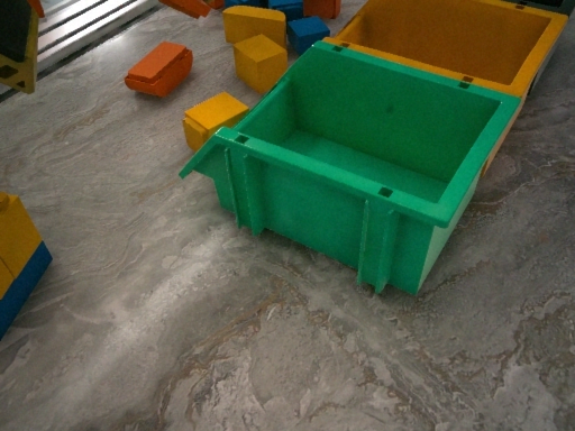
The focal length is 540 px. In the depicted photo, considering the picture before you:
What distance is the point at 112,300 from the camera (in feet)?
1.072

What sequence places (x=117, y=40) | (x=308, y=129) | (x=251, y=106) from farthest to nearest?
(x=117, y=40) → (x=251, y=106) → (x=308, y=129)

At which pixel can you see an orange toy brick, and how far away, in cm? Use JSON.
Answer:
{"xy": [175, 58], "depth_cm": 47.9}

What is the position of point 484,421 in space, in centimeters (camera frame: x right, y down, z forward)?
(9.9, 10.3, 26.8)

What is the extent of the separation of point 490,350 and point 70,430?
22.6 centimetres

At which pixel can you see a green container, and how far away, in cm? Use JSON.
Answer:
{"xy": [338, 144], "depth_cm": 41.6}

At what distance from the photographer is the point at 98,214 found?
378 mm

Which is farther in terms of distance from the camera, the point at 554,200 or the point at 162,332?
the point at 554,200

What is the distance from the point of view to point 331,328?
0.308 metres

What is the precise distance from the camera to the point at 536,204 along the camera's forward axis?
1.213 feet

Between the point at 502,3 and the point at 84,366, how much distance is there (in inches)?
15.12

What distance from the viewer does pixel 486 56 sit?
434 mm

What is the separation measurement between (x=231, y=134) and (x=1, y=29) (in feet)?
0.404

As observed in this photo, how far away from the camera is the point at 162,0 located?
1.320 ft

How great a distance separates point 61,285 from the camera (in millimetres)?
336

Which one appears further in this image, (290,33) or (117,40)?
(117,40)

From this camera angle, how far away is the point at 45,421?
27.5 cm

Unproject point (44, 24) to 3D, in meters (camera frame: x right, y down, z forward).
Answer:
(-0.266, -0.210, 0.587)

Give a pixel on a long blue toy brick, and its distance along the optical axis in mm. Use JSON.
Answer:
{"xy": [28, 275], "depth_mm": 327}

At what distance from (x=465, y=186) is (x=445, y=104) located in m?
0.091

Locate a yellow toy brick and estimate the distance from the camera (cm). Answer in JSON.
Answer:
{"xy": [266, 64], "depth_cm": 45.9}
